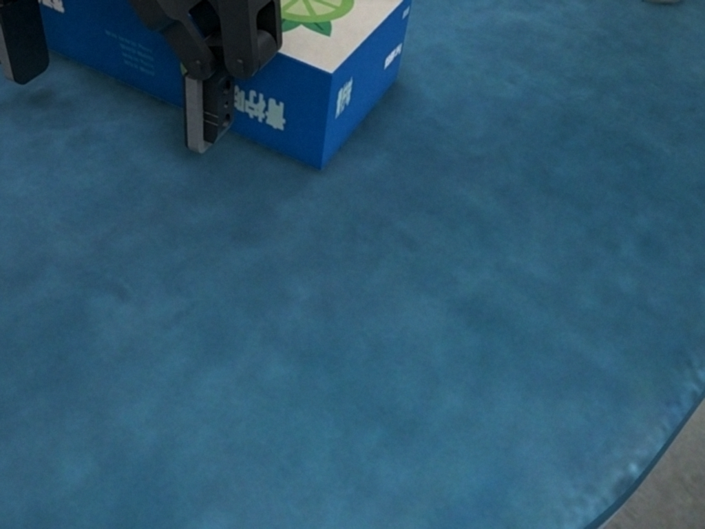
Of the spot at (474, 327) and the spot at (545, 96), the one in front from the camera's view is the spot at (474, 327).
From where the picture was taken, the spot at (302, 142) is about 31.5 cm away.
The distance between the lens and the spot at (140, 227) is 28.1 cm.
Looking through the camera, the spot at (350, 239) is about 29.2 cm away.
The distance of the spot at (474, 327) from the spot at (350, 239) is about 6.3 cm.
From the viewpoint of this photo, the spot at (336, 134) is 32.1 cm away.
